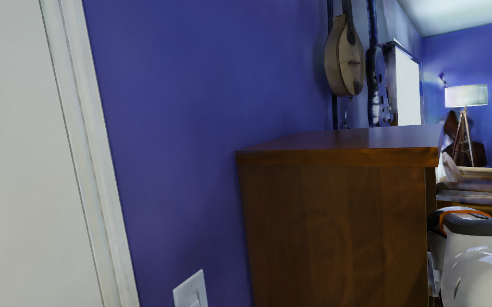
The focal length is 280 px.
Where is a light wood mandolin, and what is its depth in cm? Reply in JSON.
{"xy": [349, 57], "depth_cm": 110.1}
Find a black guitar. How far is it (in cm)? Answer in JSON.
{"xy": [375, 70], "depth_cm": 121.7}
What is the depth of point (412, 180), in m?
0.473
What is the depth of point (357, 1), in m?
1.708
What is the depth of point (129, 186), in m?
0.479
